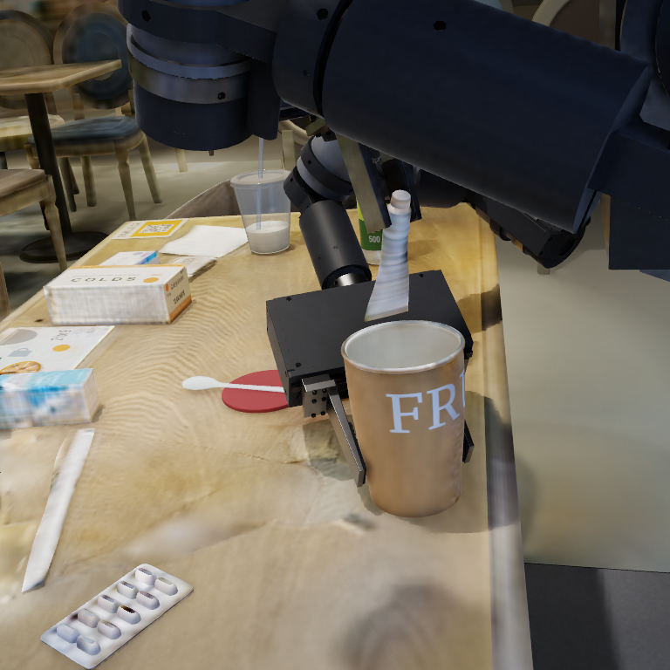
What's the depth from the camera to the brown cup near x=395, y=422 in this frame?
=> Maybe 63.4 centimeters.
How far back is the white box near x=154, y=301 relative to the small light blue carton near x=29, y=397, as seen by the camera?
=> The white box near x=154, y=301 is 22.2 centimeters farther back.
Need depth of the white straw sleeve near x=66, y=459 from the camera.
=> I'd estimate 79.8 centimeters.
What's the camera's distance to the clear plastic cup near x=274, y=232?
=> 129.9 centimeters, roughly.
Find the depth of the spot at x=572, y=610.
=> It's 112.2 centimeters away.
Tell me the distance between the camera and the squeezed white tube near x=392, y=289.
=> 64.5 centimeters, roughly.
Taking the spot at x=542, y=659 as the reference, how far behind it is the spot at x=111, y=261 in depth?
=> The spot at x=111, y=261 is farther by 22.2 centimeters.
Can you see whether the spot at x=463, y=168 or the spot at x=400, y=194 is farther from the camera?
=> Probably the spot at x=400, y=194.
